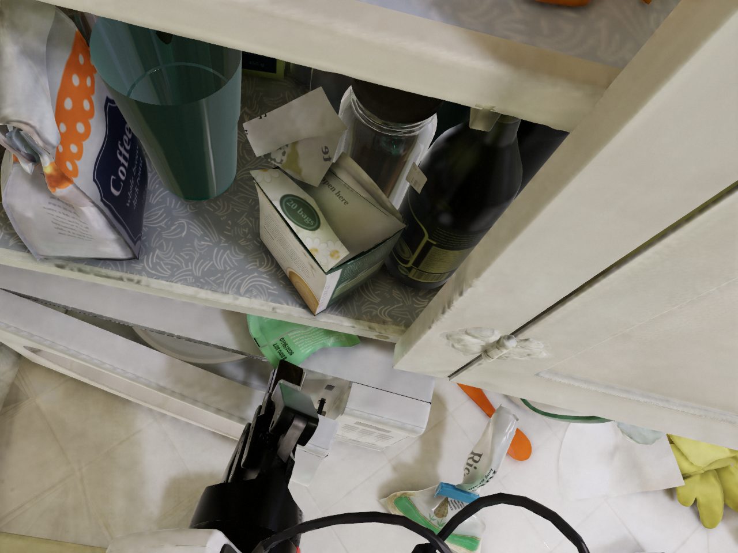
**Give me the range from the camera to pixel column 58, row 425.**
Approximately 722 mm.

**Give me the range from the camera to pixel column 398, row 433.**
Approximately 583 mm.

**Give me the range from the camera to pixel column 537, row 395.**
Approximately 459 mm.

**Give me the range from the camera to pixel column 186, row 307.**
Approximately 538 mm.

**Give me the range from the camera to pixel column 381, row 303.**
Approximately 466 mm.

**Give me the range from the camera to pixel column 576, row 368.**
Approximately 399 mm.

